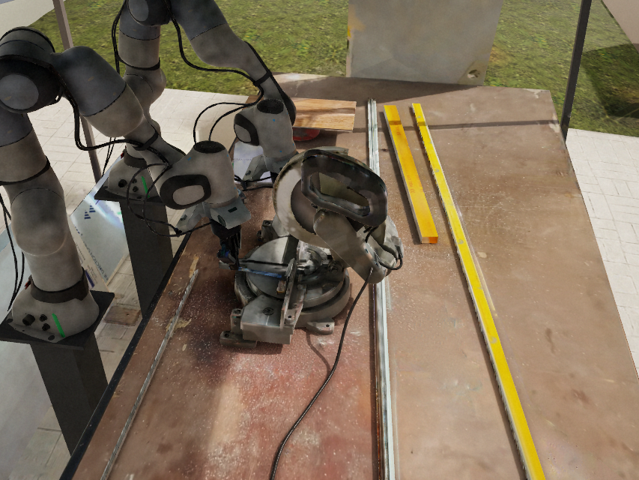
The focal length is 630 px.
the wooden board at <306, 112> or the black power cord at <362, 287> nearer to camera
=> The black power cord.
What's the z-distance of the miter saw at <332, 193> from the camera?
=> 1.50 m.
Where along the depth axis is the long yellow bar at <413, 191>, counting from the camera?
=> 2.08 m.
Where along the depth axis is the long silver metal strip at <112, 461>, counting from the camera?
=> 1.29 m.
